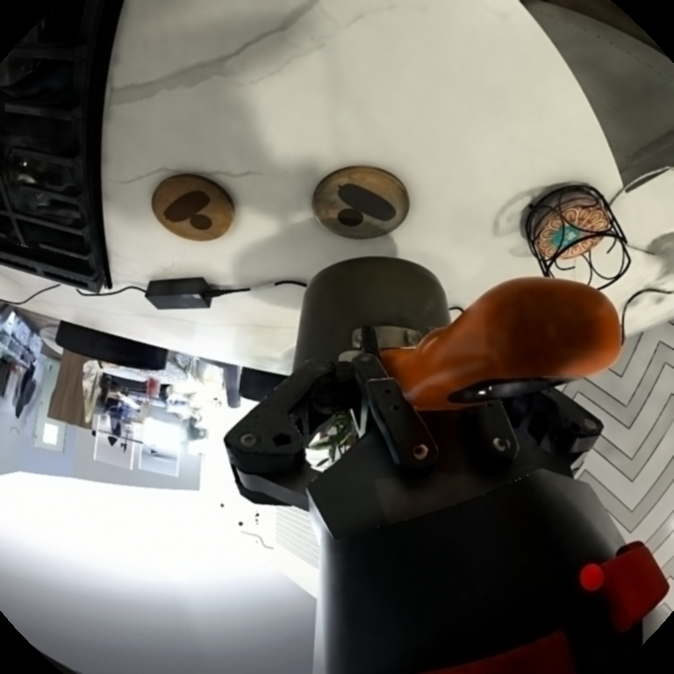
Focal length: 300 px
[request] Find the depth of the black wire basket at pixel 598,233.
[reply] Its depth is about 186 mm.
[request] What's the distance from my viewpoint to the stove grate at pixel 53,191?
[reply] 196 mm or so.
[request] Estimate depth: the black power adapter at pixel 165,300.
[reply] About 428 mm from the camera.
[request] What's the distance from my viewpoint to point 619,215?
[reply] Approximately 239 mm.
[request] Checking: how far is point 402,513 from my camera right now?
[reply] Somewhere near 61 mm.
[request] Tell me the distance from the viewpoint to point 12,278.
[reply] The camera is 369 mm from point 12,278.
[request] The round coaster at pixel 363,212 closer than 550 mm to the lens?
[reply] Yes
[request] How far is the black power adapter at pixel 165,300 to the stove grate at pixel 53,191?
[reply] 256 mm
